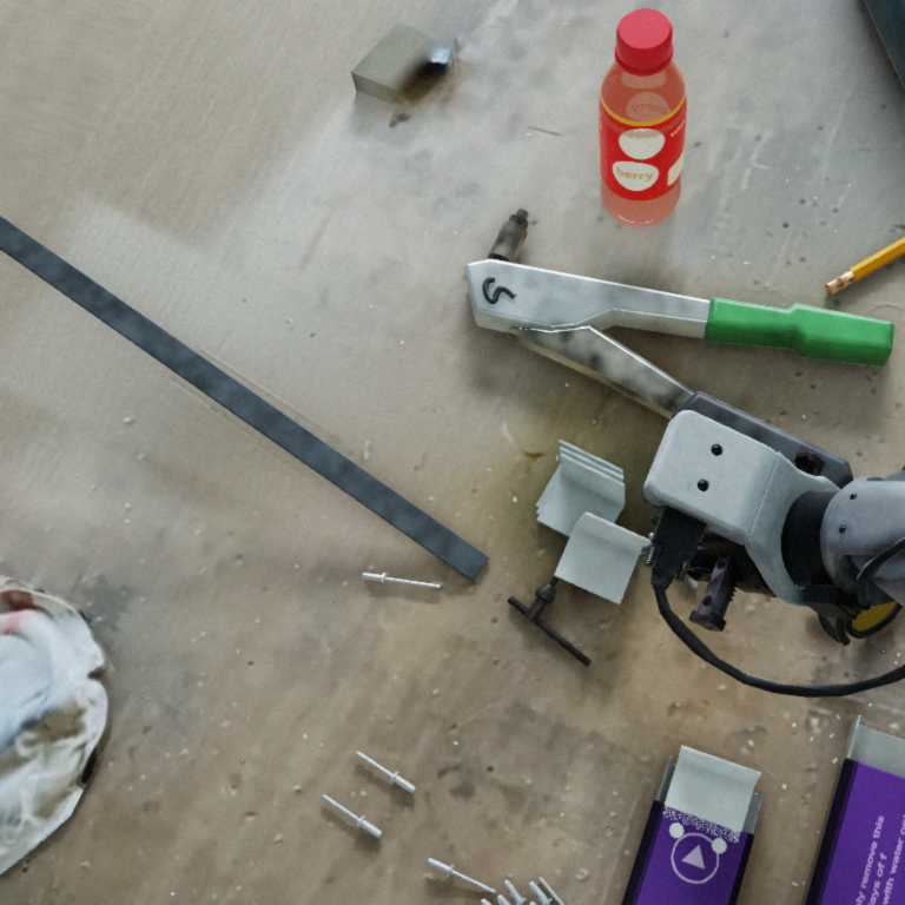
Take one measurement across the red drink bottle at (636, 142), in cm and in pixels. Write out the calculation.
Physical size: about 5.2 cm
Edge pixels: (598, 142), (684, 142)
Size in pixels = 684 - 598 = 86 px
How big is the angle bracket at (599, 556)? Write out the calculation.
Physical size: about 4.2 cm
Edge pixels: (568, 542), (632, 571)
Size in pixels = sqrt((632 - 568)^2 + (571 - 542)^2) = 70 px
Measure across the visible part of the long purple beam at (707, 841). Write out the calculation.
Physical size: about 5.4 cm
Edge pixels: (647, 823), (749, 854)
Size in pixels = sqrt((749 - 647)^2 + (854 - 823)^2) = 107 px
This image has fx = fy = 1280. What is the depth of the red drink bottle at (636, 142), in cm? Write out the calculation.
Depth = focal length * physical size / size in pixels = 1280 * 5.2 / 86 = 77.4 cm
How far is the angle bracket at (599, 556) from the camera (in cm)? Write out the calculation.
Depth = focal length * physical size / size in pixels = 1280 * 4.2 / 70 = 76.8 cm
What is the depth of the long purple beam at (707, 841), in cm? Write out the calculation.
Depth = focal length * physical size / size in pixels = 1280 * 5.4 / 107 = 64.6 cm
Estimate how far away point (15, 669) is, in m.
0.734
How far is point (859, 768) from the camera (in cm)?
67.9
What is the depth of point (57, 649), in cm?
74.9
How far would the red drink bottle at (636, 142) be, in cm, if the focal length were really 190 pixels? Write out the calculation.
Depth = focal length * physical size / size in pixels = 190 * 5.2 / 86 = 11.5 cm
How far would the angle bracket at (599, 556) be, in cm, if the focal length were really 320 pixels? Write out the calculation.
Depth = focal length * physical size / size in pixels = 320 * 4.2 / 70 = 19.2 cm
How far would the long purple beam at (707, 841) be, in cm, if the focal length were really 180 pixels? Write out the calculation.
Depth = focal length * physical size / size in pixels = 180 * 5.4 / 107 = 9.1 cm
